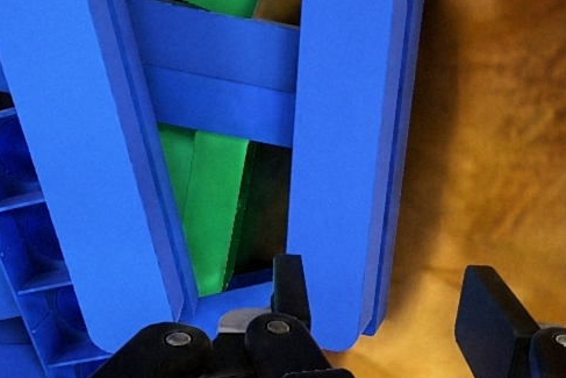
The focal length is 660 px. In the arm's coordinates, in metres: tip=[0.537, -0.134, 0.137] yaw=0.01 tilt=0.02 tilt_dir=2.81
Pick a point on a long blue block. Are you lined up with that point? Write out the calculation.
Long blue block: pixel (52, 2)
Where the gripper would land: (359, 228)
Error right in the image ~ -0.091 m
Error up in the image ~ 0.064 m
Image right, in the arm's axes = (cos(yaw), sin(yaw)) = (cos(0.01), sin(0.01)) = (1.000, 0.010)
Image up, in the arm's axes = (-sin(yaw), cos(yaw)) = (-0.010, 1.000)
Move = error right * image right + error up * image up = -0.091 * (1.000, 0.010) + 0.064 * (-0.010, 1.000) = (-0.092, 0.063) m
Target = tip + move = (0.537, -0.134) + (-0.092, 0.063) = (0.445, -0.071) m
Distance to move = sqrt((-0.092)**2 + 0.063**2) = 0.112 m
Lined up (within 0.02 m)? 0.112 >= 0.02, so no
